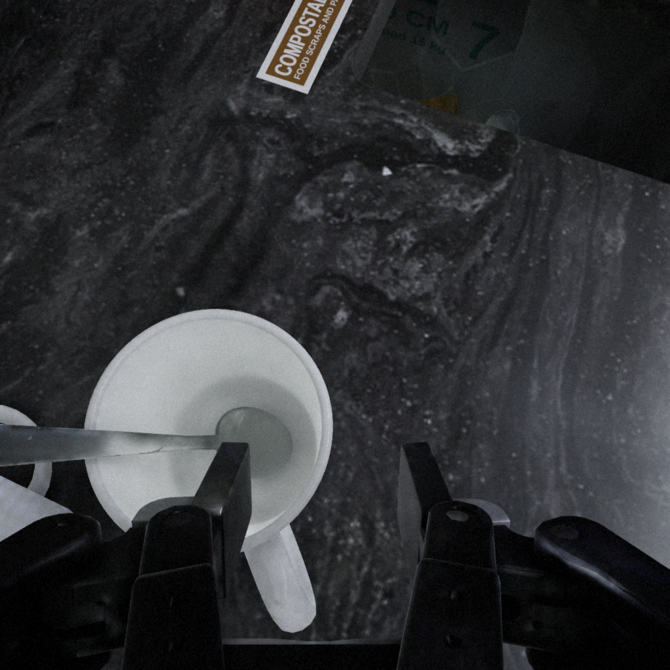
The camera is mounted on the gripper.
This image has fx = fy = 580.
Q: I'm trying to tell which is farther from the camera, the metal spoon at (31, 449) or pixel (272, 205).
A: pixel (272, 205)
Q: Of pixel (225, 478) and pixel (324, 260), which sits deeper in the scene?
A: pixel (324, 260)
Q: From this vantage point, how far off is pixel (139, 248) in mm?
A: 299 millimetres
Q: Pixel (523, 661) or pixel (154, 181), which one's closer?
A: pixel (523, 661)
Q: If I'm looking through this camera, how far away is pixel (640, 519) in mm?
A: 262 millimetres
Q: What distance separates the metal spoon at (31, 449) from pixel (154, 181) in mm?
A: 189 millimetres
